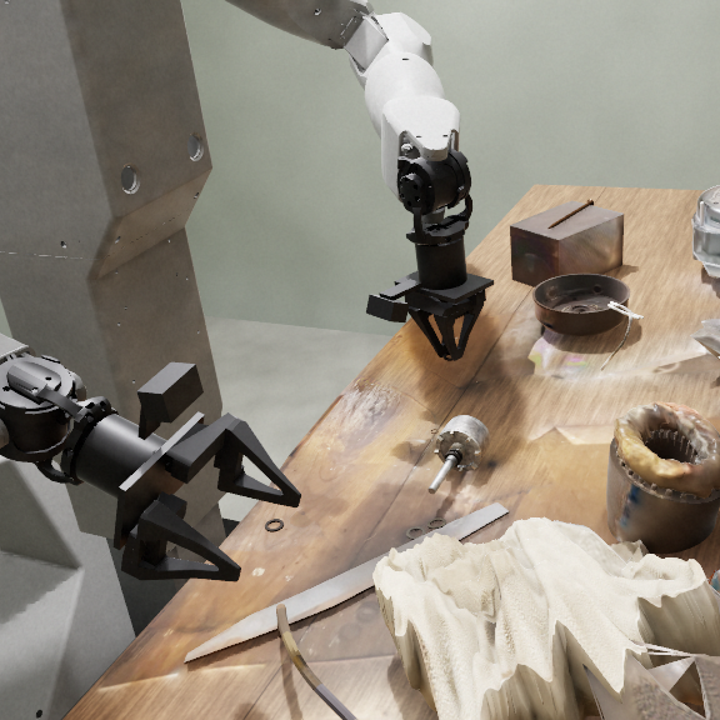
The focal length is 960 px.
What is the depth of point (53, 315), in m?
1.116
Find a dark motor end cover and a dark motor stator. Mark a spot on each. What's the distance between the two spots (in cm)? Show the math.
Dark motor end cover: pixel (573, 315), depth ≈ 125.8 cm
Dark motor stator: pixel (678, 479), depth ≈ 85.4 cm
Offset in the image plane ≈ 16.5 cm
Depth offset = 125.8 - 85.4 = 40.4 cm
Straight-line distance = √(offset in the image plane² + depth offset²) = √(16.5² + 40.4²) = 43.6 cm
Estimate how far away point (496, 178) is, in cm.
269.5
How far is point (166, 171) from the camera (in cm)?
106.9
